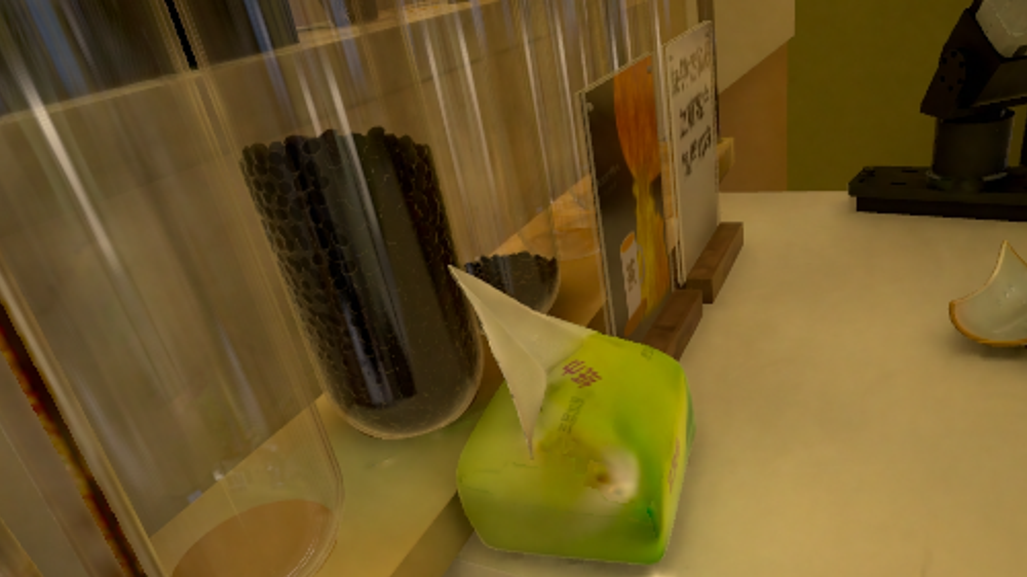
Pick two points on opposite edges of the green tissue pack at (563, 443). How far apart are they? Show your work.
Physical size: about 12.3 cm
Edge pixels: (553, 556), (574, 324)
Size in the image = sqrt((574 - 553)^2 + (556 - 324)^2) = 233 px
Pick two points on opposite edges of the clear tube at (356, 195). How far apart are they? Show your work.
Physical size: about 9.5 cm
Edge pixels: (262, 231), (439, 164)
Size in the image = sqrt((439 - 262)^2 + (231 - 164)^2) = 189 px
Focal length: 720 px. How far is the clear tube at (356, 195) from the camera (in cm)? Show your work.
Depth = focal length * physical size / size in the image = 720 * 9.5 / 189 = 36.2 cm
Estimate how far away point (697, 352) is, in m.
0.52
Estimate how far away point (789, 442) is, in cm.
41.9
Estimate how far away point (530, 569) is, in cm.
36.2
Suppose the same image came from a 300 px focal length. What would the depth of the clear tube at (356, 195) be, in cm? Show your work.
Depth = focal length * physical size / size in the image = 300 * 9.5 / 189 = 15.1 cm
